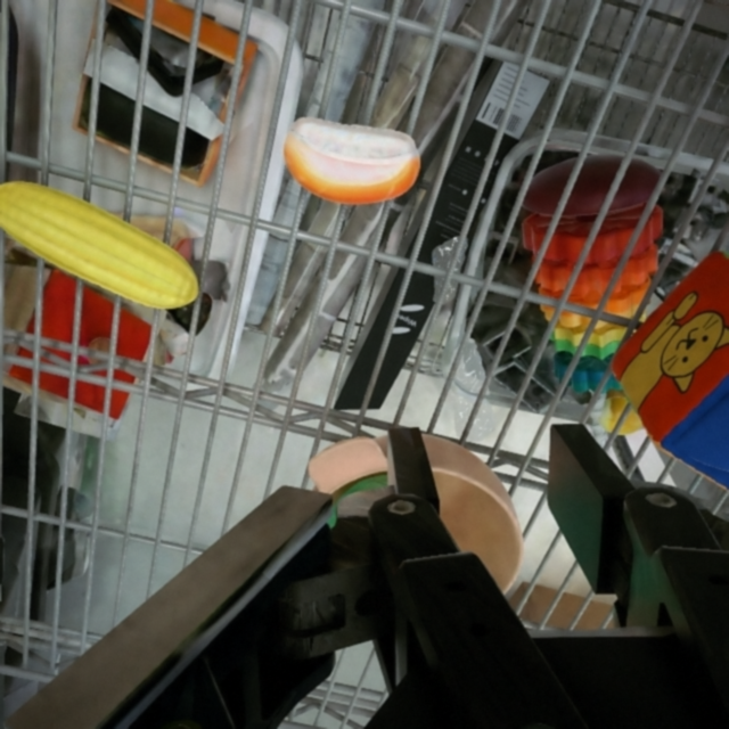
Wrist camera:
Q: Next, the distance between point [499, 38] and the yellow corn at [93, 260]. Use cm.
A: 62.4 centimetres
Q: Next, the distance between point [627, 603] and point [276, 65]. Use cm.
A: 66.7 centimetres
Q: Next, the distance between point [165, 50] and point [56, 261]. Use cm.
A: 39.9 centimetres
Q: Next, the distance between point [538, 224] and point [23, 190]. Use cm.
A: 57.9 centimetres
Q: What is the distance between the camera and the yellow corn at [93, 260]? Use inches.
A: 12.7 inches
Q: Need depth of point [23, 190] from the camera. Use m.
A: 0.316 metres
